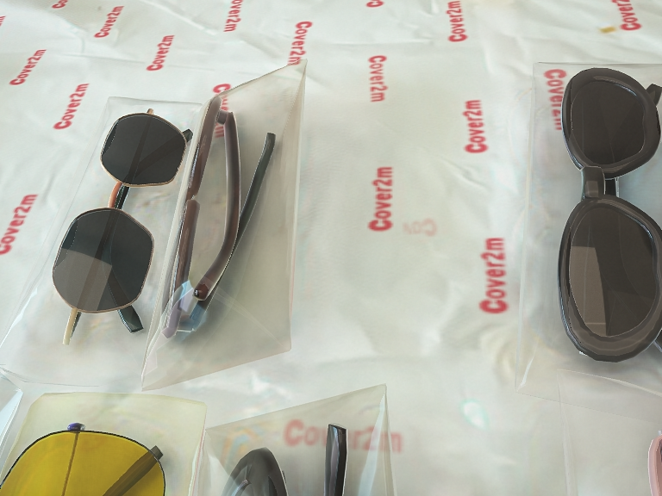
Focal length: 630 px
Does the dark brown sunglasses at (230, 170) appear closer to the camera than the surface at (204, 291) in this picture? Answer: no
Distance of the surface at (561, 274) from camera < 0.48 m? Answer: yes
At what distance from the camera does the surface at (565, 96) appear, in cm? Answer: 27.0 cm
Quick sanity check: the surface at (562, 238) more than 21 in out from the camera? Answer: no
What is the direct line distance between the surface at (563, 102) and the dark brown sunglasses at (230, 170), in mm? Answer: 145 mm
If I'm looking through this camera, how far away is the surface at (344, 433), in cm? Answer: 18.9 cm
